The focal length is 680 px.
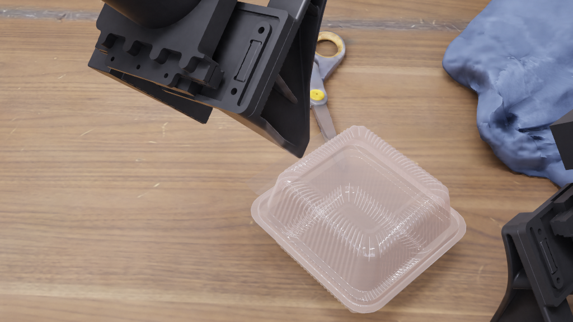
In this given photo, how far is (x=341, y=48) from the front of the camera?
725mm

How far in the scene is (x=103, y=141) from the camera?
2.101 ft

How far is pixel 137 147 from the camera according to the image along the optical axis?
0.64m

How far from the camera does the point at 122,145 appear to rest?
63.7cm

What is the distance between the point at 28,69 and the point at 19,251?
0.758 ft

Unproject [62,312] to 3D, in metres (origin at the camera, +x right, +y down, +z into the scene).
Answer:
(-0.170, 0.115, 0.520)

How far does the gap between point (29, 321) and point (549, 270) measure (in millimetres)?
370

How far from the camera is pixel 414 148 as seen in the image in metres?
0.65

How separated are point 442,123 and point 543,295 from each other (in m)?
0.32

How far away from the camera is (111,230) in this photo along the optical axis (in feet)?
1.88

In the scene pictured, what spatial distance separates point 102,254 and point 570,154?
0.37 meters

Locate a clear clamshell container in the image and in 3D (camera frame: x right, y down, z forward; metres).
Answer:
[366, 186], at (0.059, 0.019, 0.501)

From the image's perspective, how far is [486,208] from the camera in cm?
59.9

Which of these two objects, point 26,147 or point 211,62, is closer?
point 211,62

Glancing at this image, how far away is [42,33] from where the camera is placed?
0.74m

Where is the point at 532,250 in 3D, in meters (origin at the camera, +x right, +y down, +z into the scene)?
(0.132, 0.048, 0.367)

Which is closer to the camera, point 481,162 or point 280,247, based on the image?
point 280,247

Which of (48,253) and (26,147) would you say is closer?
(48,253)
